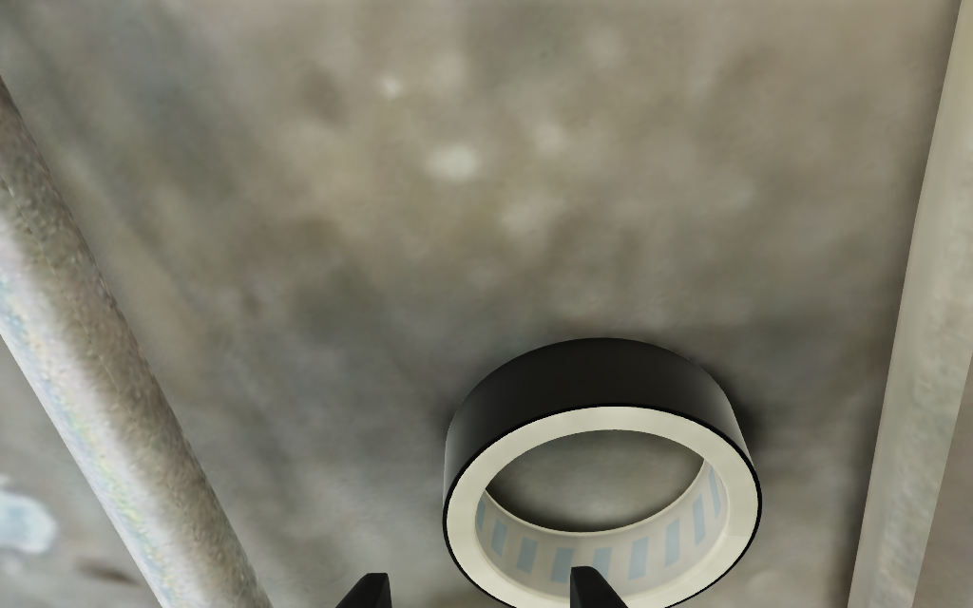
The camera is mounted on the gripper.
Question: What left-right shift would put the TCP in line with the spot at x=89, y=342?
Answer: 0.047 m left, more or less.

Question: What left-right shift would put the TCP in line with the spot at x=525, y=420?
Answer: 0.006 m right, more or less.

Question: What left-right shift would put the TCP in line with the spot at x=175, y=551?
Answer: 0.041 m left, more or less.

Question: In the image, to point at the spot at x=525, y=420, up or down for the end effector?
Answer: Should be up.

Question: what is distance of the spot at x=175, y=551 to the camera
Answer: I'd say 0.112 m.

